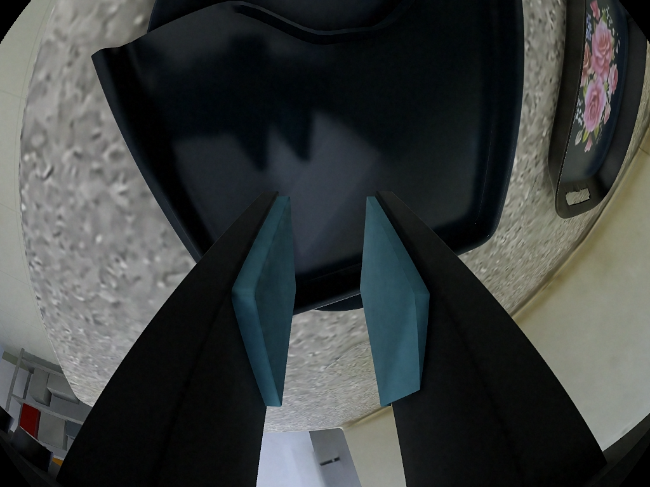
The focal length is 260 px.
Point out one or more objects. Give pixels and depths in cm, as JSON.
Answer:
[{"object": "black floral tray", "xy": [581, 148], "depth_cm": 15.9}]

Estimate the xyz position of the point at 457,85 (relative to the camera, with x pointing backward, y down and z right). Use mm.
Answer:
(-92, -70, 59)

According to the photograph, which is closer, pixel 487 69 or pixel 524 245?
pixel 487 69

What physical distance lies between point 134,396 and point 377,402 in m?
0.563

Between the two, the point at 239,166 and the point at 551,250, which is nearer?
the point at 239,166

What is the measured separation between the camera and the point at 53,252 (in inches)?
4.01

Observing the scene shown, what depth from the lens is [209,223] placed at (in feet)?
0.347

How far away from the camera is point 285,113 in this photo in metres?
0.086

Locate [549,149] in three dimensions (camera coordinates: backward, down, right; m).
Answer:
(-0.150, -0.077, 0.184)

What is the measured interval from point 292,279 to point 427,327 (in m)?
0.043

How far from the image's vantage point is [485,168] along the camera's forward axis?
12.5 cm

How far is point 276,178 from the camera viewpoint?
10.2 cm

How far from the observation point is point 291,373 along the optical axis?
26.1 cm

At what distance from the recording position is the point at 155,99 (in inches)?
2.69

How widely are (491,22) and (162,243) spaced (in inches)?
7.87

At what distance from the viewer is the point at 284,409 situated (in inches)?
13.72

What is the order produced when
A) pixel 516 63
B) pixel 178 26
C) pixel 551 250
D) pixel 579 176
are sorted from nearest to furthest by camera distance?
pixel 178 26 < pixel 516 63 < pixel 579 176 < pixel 551 250

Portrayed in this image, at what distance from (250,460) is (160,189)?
0.083m
